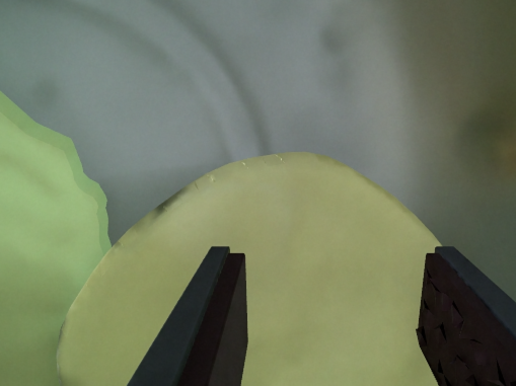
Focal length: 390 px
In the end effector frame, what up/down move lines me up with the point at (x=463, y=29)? 0.051 m up.
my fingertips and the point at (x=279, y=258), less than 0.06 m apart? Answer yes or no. Yes.
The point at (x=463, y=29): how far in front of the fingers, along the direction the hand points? Approximately 0.026 m.
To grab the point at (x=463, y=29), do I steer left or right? Right.
